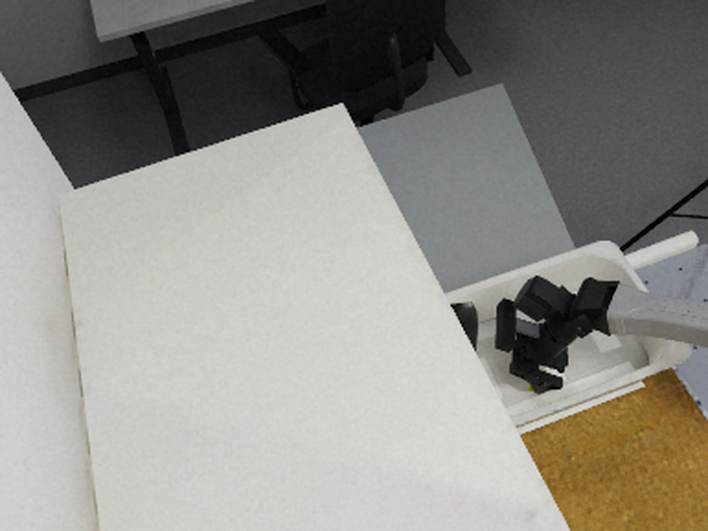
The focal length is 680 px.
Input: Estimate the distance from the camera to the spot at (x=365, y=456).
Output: 58.3 centimeters.
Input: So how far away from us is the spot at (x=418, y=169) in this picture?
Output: 190.2 centimeters.
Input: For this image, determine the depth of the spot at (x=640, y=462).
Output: 115.6 centimeters.
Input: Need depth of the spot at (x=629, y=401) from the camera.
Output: 122.5 centimeters.
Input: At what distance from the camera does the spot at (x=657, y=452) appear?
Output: 116.2 centimeters.
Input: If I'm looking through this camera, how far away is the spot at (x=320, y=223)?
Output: 75.2 centimeters.
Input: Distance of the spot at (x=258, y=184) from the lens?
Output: 80.1 centimeters.
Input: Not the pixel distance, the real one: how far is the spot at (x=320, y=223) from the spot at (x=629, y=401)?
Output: 78.3 centimeters.
